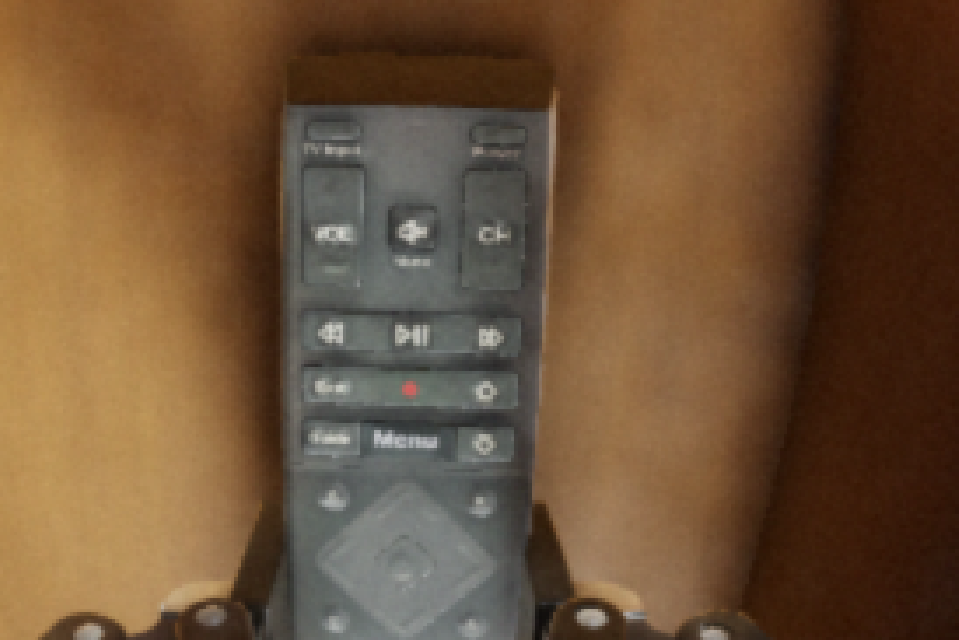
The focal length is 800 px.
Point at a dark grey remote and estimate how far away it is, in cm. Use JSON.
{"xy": [428, 382], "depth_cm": 13.2}
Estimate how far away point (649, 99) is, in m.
0.14
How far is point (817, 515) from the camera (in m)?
0.15
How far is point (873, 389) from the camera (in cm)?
13.2
